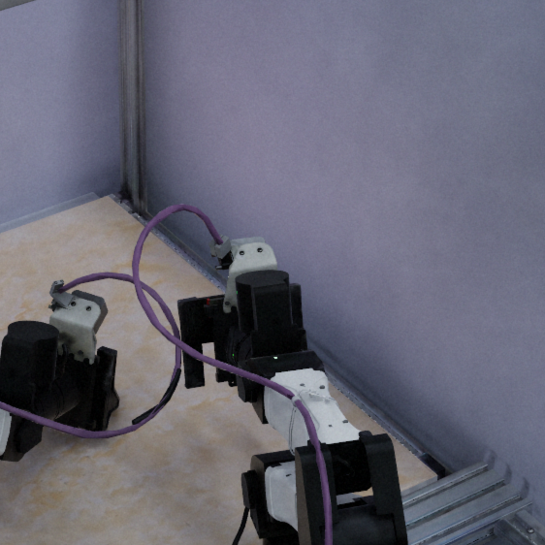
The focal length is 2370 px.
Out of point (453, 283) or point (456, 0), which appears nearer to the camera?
point (456, 0)

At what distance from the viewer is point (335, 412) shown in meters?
2.309

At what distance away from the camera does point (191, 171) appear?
10.164 ft

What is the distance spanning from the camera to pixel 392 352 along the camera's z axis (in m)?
2.824

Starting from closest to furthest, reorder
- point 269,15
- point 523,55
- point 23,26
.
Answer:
point 523,55
point 269,15
point 23,26

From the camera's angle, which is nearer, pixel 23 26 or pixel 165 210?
pixel 165 210

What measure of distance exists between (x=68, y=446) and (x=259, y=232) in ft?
1.392

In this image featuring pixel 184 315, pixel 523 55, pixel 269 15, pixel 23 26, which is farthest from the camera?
pixel 23 26

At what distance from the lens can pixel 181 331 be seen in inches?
101.92

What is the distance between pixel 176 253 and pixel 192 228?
0.129ft

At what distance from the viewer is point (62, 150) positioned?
3145 mm

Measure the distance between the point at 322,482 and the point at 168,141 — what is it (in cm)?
102.7

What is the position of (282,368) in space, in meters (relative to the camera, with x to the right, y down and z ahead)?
(0.010, 0.098, 2.407)

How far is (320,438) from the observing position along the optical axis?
2.252m

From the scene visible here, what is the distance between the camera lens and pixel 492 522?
2647 mm

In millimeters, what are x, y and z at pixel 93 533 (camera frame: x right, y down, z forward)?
(-198, 289, 2615)

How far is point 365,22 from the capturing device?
104.06 inches

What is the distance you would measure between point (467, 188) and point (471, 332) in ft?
0.593

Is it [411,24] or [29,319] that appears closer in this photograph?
[411,24]

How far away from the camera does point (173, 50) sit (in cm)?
303.4

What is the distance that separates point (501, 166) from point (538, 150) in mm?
72

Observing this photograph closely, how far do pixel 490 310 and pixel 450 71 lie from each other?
276 millimetres

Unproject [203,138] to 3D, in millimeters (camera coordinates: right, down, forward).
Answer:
(-89, -173, 3043)
